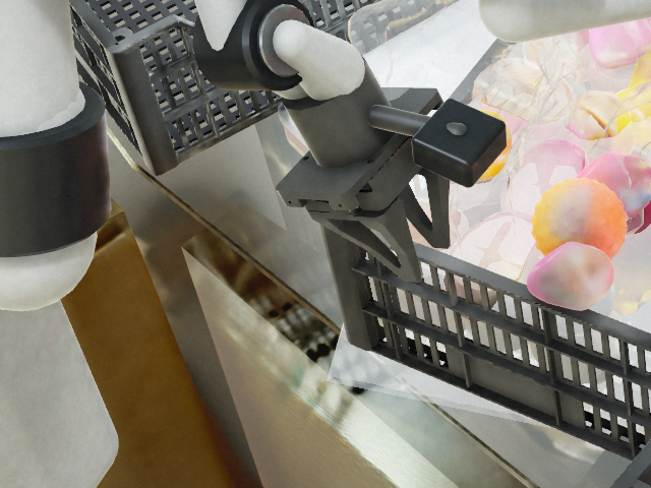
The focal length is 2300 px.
In this image, which is closer: pixel (318, 56) or pixel (158, 191)?
A) pixel (318, 56)
B) pixel (158, 191)
A

Check if pixel (392, 233) is closer to camera than pixel (120, 165).
A) Yes
B) No
A

Estimate depth: the black crate at (543, 402).
A) 0.19 m
B) 0.78 m
C) 0.39 m
D) 1.57 m
D

Compare pixel (9, 226) with pixel (185, 133): which one is closer to the camera?
A) pixel (185, 133)
B) pixel (9, 226)
B

what depth is pixel (84, 69) at
A) 1.96 m
B) 1.31 m
C) 2.94 m
D) 4.39 m
A

